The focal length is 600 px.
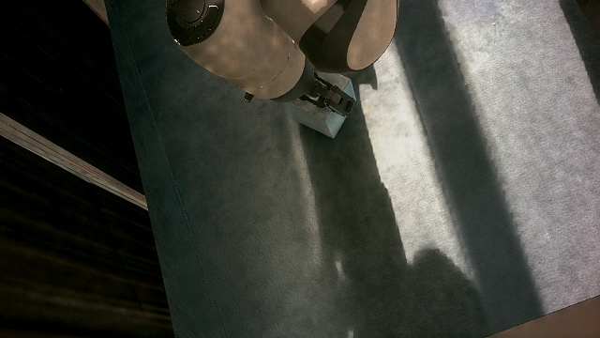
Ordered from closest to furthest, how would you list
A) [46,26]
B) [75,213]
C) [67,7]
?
[75,213], [46,26], [67,7]

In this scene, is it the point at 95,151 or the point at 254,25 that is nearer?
the point at 254,25

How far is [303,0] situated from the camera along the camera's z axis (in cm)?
54.1

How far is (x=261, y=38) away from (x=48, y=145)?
0.495m

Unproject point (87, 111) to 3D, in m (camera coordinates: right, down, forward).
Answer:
(-0.403, -0.109, 1.134)

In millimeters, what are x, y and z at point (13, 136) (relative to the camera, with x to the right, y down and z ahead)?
(-398, -45, 831)

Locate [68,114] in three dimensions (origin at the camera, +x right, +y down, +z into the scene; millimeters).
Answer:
(-408, -97, 1057)

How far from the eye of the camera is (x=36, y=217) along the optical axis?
0.761 meters

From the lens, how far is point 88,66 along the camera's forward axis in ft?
3.995

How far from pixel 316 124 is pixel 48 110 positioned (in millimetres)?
457

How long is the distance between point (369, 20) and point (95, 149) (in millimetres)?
733

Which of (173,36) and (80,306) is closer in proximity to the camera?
(173,36)

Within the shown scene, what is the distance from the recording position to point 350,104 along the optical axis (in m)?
0.778

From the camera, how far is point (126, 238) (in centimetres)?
100.8

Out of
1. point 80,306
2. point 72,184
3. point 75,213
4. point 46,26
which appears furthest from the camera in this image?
point 46,26

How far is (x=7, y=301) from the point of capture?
599 mm

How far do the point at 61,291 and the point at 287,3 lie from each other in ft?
1.415

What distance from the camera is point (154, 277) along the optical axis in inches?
40.09

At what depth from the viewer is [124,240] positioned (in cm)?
99.5

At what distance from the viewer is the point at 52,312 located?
66.4cm

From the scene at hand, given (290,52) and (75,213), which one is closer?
(290,52)

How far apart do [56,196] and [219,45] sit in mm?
437

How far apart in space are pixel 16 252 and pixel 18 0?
550 millimetres
